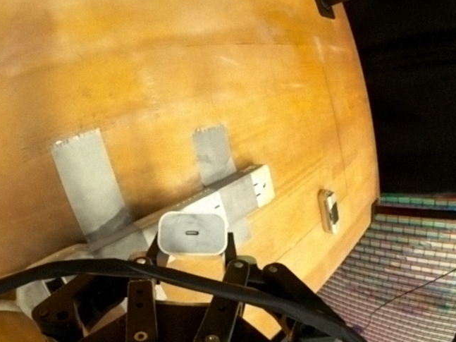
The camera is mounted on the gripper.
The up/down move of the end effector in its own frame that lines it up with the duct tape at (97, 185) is 3.0 cm up.
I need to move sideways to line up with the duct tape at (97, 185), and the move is 9.0 cm to the left.
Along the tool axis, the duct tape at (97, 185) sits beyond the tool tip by 3.7 cm.
